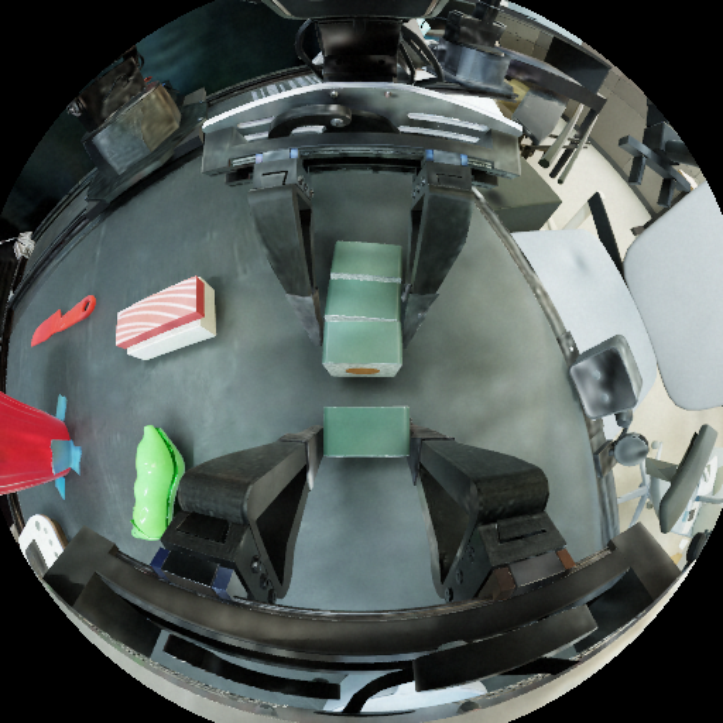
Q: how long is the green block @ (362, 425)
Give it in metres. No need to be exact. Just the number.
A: 0.04
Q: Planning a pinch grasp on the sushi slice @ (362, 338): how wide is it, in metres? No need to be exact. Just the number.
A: 0.04
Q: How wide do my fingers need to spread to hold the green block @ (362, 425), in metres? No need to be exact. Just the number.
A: 0.02
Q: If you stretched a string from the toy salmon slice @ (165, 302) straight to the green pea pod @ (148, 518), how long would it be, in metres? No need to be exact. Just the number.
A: 0.14
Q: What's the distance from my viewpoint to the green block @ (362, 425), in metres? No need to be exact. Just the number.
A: 0.11
